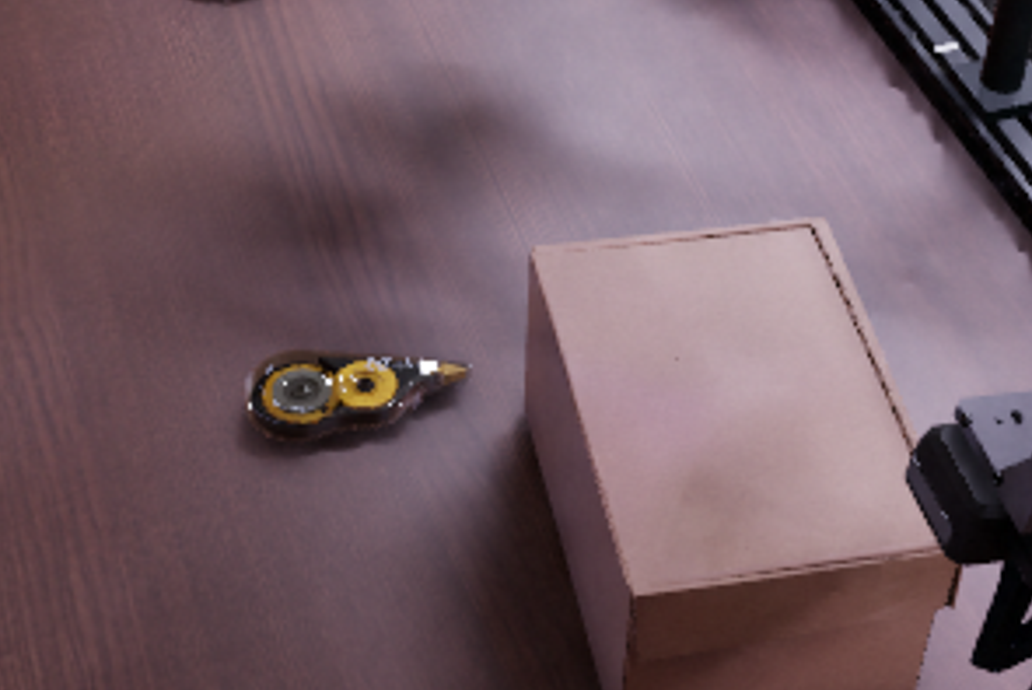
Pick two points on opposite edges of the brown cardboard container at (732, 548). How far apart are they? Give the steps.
True size ~ 16.4 cm
Edge pixels: (552, 518), (909, 419)
Apparent size = sqrt((909 - 552)**2 + (518 - 419)**2) = 370 px
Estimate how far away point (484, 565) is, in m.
0.963
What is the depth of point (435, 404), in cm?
103.3
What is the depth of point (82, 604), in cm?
93.0
